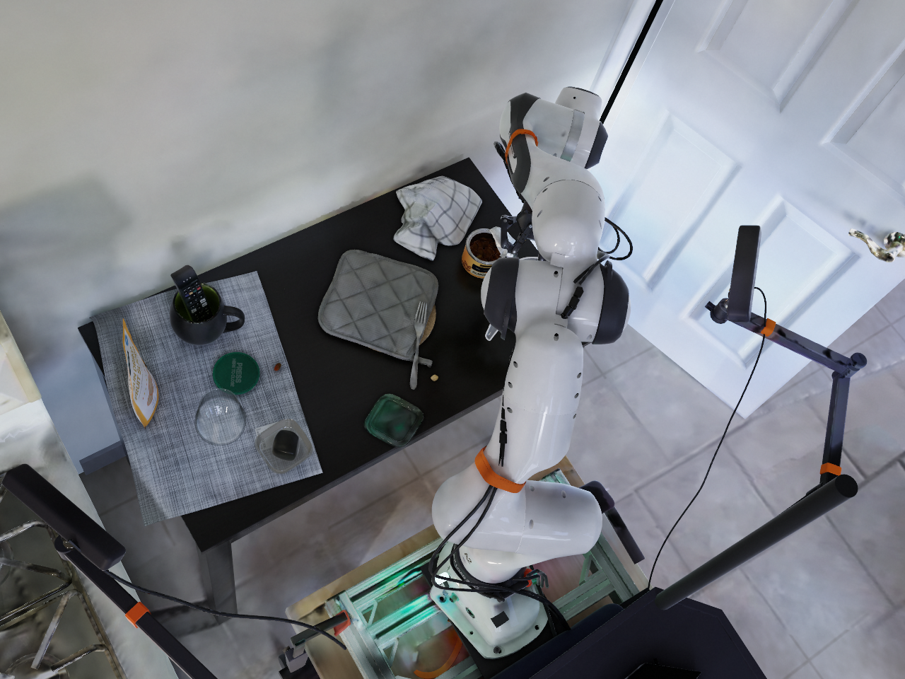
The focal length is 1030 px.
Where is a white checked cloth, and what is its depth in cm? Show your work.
Location: (429, 218)
Endpoints: (398, 198), (466, 232)
Size in the image = sqrt((466 - 398)^2 + (232 - 198)^2) = 76 px
True size: about 16.3 cm
Depth = focal length * true size / size in the image = 1030 * 16.3 / 76 = 220.9 cm
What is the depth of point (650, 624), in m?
1.745
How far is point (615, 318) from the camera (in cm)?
146.9
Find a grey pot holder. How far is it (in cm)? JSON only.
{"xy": [365, 307], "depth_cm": 205.1}
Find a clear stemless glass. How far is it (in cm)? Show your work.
Location: (222, 427)
Endpoints: (220, 388), (220, 445)
Size in the image = 445 - 388 = 57 px
True size: about 10.5 cm
Depth = focal length * true size / size in the image = 1030 * 10.5 / 57 = 189.7 cm
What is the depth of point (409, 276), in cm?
209.8
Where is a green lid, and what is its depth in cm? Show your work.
Location: (235, 370)
Endpoints: (215, 363), (257, 381)
Size in the image = sqrt((257 - 215)^2 + (381 - 363)^2) = 46 px
True size: about 8.8 cm
Depth = focal length * true size / size in the image = 1030 * 8.8 / 46 = 197.0 cm
